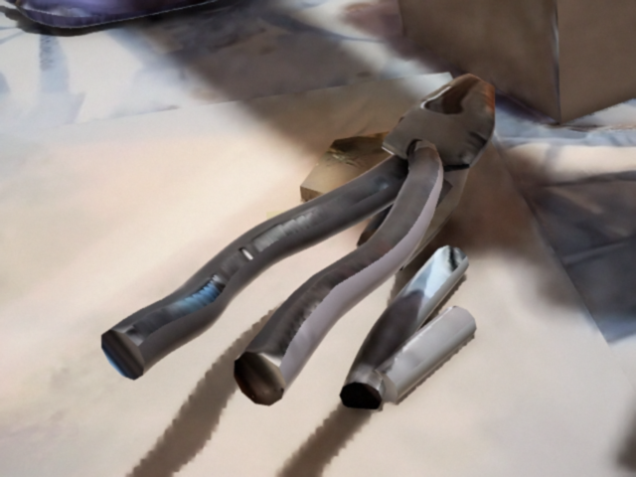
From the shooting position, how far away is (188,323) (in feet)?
1.110

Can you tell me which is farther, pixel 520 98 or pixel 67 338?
pixel 520 98

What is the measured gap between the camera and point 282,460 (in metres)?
0.359

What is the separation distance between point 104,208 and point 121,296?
57 millimetres

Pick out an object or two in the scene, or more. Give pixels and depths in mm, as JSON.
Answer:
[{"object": "dark grey pliers", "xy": [269, 366], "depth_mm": 303}]

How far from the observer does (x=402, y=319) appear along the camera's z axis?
0.392 metres

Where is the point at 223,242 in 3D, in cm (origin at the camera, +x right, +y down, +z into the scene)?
(-3.2, 0.2, 45.2)

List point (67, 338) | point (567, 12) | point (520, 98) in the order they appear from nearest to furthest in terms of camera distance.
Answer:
point (67, 338)
point (567, 12)
point (520, 98)

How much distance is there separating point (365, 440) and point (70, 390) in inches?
3.58

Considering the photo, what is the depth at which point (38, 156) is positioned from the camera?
515 millimetres

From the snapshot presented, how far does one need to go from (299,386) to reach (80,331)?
7.6 cm

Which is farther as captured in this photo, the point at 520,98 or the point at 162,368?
the point at 520,98

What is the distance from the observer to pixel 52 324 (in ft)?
1.381

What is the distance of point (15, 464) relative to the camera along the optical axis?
367 mm

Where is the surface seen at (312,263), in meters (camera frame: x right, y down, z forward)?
(-0.002, 0.008, 0.437)

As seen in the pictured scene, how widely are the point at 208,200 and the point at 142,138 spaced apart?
58 millimetres

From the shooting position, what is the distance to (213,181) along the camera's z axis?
19.17 inches

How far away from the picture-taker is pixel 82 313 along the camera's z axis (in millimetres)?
424
